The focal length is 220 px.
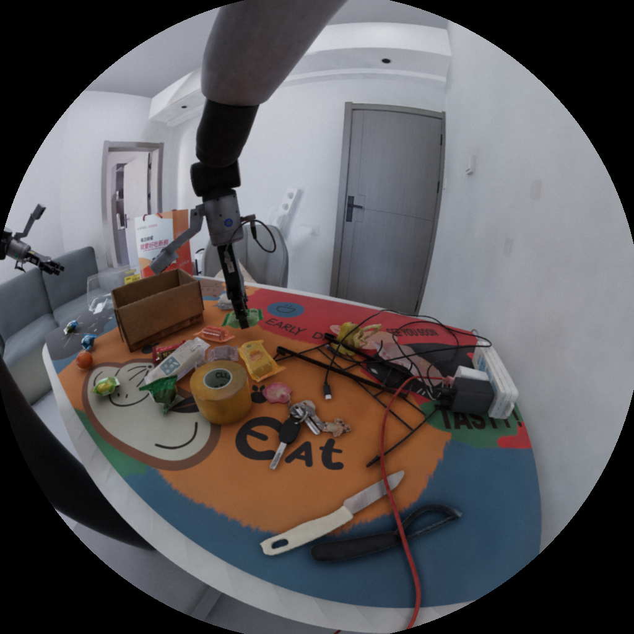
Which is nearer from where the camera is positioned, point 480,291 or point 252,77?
point 252,77

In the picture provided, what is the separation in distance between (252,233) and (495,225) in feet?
2.401

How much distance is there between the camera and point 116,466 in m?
0.146

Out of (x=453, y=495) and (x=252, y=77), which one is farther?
(x=453, y=495)

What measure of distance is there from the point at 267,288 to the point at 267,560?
66.0cm

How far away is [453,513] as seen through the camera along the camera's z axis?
13.5 cm

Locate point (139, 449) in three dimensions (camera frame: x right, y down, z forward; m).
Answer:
(-0.217, 0.163, 0.179)

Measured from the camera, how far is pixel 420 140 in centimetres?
127.7

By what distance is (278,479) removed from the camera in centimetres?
18.9

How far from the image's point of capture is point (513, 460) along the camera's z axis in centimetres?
17.5

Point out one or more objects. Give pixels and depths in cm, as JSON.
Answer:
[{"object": "black charger", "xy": [478, 399], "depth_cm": 24.1}, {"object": "brown cardboard box", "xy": [178, 303], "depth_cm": 39.5}, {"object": "white handled knife", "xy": [360, 499], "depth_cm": 16.8}, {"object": "yellow tape roll", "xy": [220, 404], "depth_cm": 22.7}, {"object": "wrapped snack pack", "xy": [180, 356], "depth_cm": 29.9}]

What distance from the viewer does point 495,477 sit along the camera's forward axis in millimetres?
164

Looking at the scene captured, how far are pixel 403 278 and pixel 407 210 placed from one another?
591 millimetres

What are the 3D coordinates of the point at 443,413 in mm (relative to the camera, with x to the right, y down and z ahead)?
(186, 142, 272)

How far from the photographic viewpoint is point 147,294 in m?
0.446

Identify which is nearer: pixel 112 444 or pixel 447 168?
pixel 112 444

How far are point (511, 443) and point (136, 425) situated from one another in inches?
20.79

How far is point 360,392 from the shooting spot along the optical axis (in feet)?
1.035
